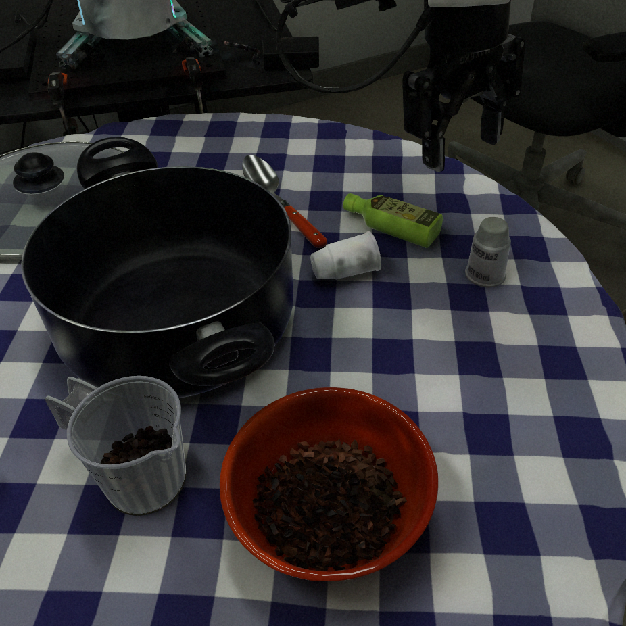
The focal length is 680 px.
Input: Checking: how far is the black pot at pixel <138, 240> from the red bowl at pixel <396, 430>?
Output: around 15.2 inches
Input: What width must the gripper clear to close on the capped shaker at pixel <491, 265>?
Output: around 1.6 inches
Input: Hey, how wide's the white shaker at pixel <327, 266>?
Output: around 1.6 inches
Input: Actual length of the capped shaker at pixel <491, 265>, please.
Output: around 3.1 inches
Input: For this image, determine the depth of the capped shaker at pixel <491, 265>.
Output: around 28.5 inches
